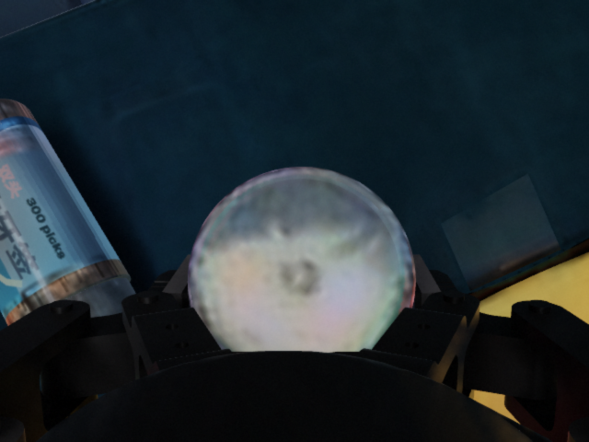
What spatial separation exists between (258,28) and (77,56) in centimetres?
9.4

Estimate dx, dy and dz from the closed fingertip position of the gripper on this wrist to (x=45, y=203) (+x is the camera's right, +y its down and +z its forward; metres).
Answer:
(-0.107, -0.028, 0.078)

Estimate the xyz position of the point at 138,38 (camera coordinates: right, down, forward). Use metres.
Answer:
(-0.080, -0.094, 0.331)

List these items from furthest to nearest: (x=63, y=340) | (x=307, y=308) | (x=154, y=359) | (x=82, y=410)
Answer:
(x=307, y=308), (x=63, y=340), (x=154, y=359), (x=82, y=410)

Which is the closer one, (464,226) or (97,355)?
(97,355)

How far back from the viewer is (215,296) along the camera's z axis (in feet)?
0.501

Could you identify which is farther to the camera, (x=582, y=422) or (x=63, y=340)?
(x=63, y=340)

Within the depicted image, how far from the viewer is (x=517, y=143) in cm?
31.7

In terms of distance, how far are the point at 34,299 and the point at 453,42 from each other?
0.766 ft

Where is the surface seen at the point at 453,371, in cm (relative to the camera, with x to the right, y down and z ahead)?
(3.1, 3.0, 12.4)

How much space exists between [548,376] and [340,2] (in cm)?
24.5

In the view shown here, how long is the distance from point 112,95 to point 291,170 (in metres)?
0.198

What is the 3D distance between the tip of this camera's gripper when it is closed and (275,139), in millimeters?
143

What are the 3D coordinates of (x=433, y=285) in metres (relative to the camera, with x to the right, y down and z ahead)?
(0.035, 0.016, 0.160)

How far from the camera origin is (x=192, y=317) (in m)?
0.126

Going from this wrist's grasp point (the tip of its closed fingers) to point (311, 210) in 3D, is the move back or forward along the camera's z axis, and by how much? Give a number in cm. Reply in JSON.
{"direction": "back", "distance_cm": 3.3}

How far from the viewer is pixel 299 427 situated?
0.049m

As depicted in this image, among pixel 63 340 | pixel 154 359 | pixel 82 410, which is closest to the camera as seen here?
pixel 82 410

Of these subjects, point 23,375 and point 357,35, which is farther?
point 357,35

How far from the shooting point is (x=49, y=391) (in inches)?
5.63

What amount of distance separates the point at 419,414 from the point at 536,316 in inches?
3.65

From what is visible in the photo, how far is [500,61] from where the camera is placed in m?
0.324

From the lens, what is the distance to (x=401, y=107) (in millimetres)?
322

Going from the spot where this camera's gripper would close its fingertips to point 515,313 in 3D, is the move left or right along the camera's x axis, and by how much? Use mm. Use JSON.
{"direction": "right", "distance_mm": 46}

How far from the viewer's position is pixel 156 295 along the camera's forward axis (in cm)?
14.8

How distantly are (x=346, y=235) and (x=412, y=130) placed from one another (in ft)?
0.576

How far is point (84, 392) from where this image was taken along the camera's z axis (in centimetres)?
14.4
